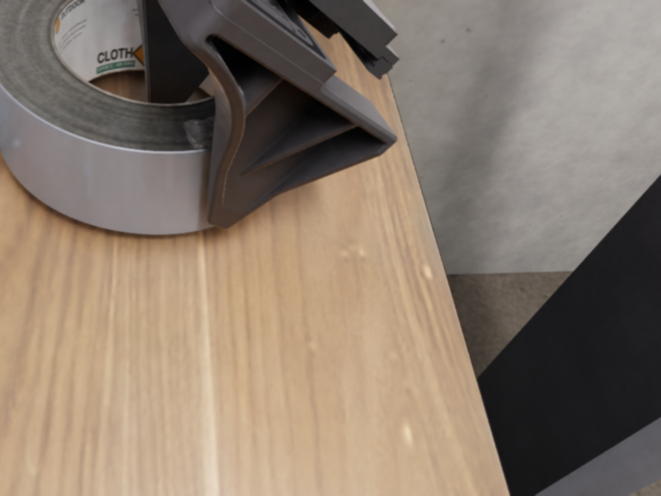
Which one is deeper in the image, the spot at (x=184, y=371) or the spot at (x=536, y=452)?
The spot at (x=536, y=452).
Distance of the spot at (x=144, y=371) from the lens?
About 25.5 centimeters.
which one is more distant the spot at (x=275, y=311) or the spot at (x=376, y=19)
The spot at (x=275, y=311).
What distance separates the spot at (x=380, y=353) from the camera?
About 28.0 centimeters.
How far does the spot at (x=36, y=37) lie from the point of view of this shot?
About 26.3 centimeters.
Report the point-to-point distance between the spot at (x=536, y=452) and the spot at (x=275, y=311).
About 46.3 centimeters.
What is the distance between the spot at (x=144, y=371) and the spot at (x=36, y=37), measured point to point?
About 13.8 centimeters.
